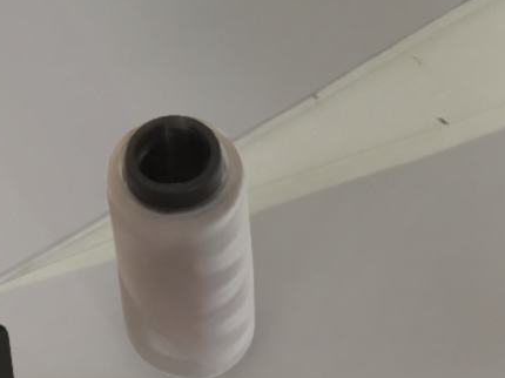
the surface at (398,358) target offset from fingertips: 6 centimetres to the right / 11 centimetres down / 20 centimetres forward.
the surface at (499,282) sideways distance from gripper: 11 centimetres to the right.
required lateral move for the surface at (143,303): Left.
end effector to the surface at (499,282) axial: 23 centimetres.
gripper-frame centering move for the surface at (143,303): 4 centimetres to the left / 7 centimetres down.
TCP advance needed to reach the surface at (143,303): 17 centimetres.
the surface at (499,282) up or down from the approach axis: Down.
